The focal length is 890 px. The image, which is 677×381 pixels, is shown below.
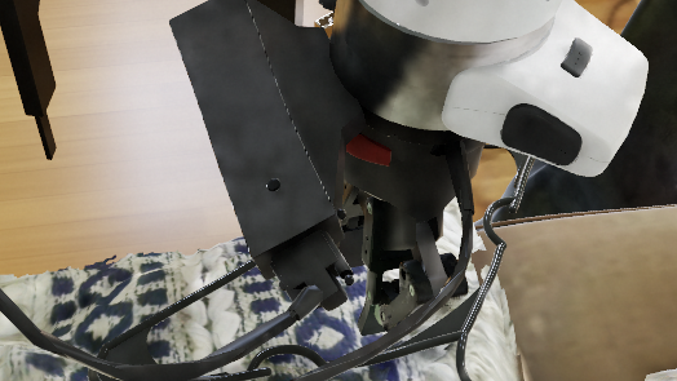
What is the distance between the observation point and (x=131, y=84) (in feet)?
5.11

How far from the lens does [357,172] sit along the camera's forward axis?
407 millimetres

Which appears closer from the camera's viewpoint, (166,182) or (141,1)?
(166,182)

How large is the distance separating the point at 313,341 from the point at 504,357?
0.467 ft

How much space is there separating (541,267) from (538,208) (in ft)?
0.90

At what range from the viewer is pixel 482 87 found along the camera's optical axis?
341 millimetres

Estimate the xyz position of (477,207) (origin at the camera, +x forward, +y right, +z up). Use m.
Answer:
(1.427, 0.219, -0.027)

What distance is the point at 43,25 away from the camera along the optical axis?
1.64 meters

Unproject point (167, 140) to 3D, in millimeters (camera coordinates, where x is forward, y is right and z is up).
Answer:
(1481, -286, 84)

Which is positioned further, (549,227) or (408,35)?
(549,227)

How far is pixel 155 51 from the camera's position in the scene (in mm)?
1614

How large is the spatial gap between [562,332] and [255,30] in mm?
465

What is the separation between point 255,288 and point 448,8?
1.074ft

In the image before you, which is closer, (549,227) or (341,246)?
(341,246)

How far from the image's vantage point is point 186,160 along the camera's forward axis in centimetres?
145.5

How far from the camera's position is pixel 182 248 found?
134.6 centimetres

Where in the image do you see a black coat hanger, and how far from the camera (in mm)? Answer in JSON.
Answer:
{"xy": [443, 333], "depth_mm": 572}

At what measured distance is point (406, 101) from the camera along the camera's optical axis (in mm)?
355
